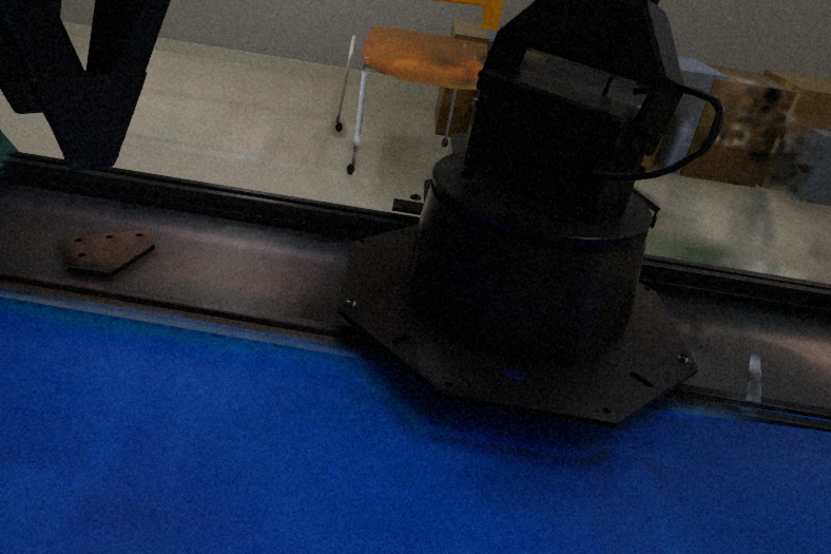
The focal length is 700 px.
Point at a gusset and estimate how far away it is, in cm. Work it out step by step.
Pixel: (105, 252)
Edge pixels: (65, 258), (150, 251)
Apparent span = √((150 − 65)² + (258 − 251)²) = 85 px
True span ≈ 5.5 cm
Distance = focal length × true span ÷ apparent span = 700 × 5.5 ÷ 85 = 45.3 cm
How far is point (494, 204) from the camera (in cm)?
36.4
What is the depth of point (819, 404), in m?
0.438
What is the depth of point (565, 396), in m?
0.348
